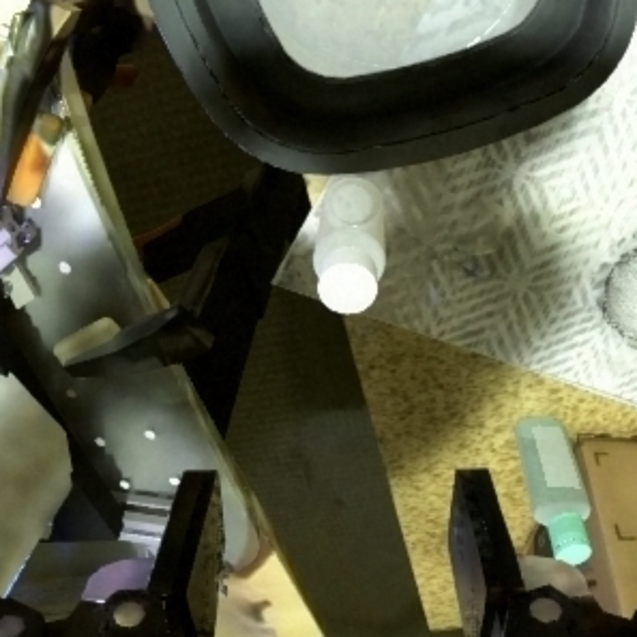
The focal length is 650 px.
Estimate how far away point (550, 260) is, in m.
0.372
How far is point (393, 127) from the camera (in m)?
0.237
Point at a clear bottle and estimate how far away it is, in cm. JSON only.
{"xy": [550, 490], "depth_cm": 37.8}
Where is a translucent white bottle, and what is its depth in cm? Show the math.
Location: (352, 198)
Edges: (317, 225), (383, 230)
Apparent span = sqrt((383 - 317)^2 + (230 - 225)^2) = 66 px
Real span ≈ 3.2 cm
Distance = focal length * real span / apparent span = 650 * 3.2 / 66 = 31.5 cm
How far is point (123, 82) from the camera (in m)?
0.448
